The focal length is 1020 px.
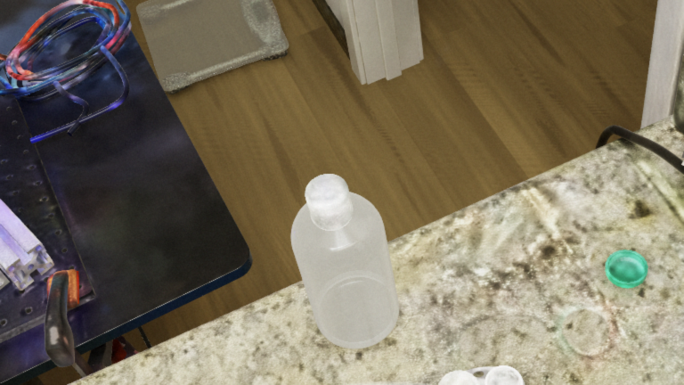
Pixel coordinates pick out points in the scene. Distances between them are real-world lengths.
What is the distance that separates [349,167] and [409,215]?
170 millimetres

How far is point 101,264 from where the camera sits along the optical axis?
1.016 m

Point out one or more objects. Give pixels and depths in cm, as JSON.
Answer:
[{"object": "green bottle cap", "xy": [619, 270], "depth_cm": 79.0}, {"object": "black power cord", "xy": [663, 151], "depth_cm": 78.5}, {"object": "clear bottle", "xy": [366, 316], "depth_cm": 74.5}]

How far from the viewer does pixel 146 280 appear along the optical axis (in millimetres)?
997

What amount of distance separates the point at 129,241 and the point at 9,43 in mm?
367

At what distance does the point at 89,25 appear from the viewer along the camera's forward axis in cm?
123.9

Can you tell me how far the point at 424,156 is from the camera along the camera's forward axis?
1984 mm

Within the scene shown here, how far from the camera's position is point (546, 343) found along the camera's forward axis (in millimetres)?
763

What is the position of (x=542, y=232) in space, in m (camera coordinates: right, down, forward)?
(0.163, 0.032, 0.824)

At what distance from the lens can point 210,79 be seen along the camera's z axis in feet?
7.217

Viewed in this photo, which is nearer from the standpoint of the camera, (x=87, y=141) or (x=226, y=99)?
(x=87, y=141)

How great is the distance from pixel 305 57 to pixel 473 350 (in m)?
1.500

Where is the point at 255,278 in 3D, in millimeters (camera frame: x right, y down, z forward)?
(-160, 158, 1866)

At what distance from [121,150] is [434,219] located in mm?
889

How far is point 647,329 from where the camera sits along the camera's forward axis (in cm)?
75.8

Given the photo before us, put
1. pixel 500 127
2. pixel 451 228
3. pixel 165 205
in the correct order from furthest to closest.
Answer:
pixel 500 127 → pixel 165 205 → pixel 451 228

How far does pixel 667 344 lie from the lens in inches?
29.46

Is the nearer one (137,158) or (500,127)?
(137,158)
